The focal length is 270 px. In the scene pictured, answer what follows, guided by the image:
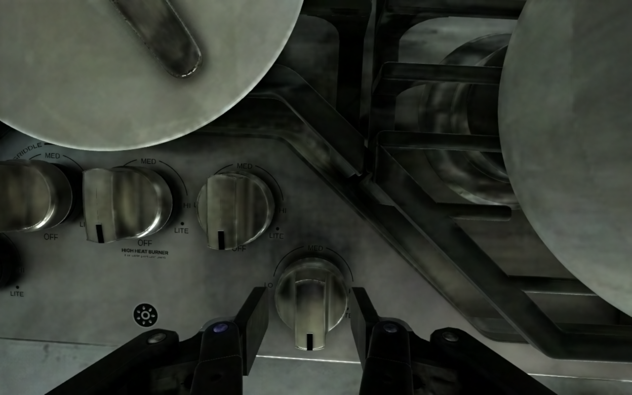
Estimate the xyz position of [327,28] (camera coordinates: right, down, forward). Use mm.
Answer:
(9, -128, 203)

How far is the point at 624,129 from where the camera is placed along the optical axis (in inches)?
2.62

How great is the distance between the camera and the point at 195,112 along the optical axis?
130 mm

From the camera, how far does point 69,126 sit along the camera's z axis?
0.131m

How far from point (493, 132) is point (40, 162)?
26.9cm

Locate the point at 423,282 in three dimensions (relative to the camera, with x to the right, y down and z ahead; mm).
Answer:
(69, 54, 171)

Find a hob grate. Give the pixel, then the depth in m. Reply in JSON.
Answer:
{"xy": [349, 148], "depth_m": 0.140}

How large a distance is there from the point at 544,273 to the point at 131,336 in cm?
29.4

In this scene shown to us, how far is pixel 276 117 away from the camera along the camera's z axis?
0.664ft

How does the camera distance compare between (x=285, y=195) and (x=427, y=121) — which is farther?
(x=427, y=121)

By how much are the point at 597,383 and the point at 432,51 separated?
25.7cm

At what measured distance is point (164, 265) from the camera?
0.175 meters

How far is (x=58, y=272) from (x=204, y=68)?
16.8cm

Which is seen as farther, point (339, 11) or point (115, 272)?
point (115, 272)

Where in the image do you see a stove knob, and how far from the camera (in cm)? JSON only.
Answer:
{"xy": [321, 291], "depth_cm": 13.5}

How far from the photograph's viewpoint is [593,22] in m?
0.072

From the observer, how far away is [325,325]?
0.482 feet

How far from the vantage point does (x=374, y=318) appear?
10.5 cm

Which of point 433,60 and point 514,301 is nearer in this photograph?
point 514,301
